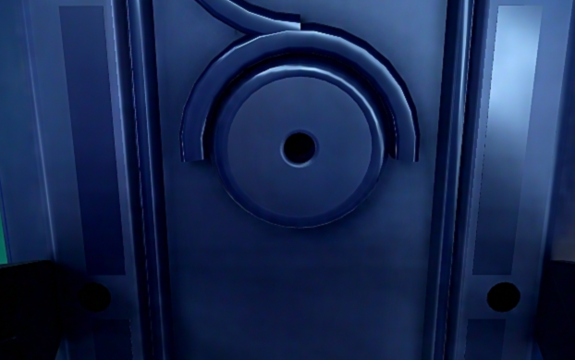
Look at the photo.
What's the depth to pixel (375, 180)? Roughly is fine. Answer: 10 cm.
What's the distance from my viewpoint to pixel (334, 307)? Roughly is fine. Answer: 11 cm.
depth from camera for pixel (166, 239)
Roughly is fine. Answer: 11 cm.
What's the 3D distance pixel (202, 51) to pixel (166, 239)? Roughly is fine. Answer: 3 cm.
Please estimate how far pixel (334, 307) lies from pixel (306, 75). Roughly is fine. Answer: 4 cm.
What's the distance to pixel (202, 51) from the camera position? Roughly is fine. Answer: 10 cm.
